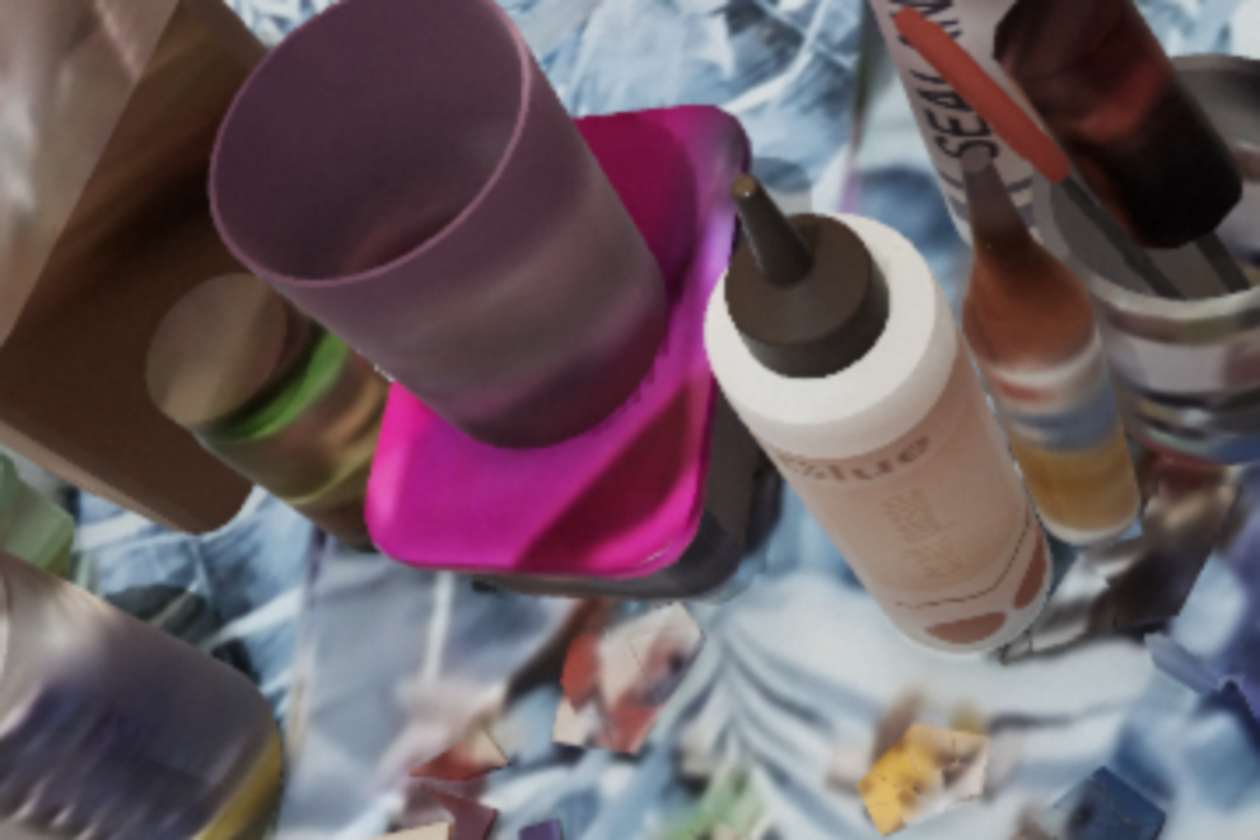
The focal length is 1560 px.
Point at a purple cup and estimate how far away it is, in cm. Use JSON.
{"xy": [516, 274], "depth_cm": 42.3}
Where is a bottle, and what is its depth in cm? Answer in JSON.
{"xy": [1072, 435], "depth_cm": 42.4}
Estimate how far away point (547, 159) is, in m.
0.418
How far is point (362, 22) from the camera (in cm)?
46.1
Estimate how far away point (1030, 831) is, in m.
0.463
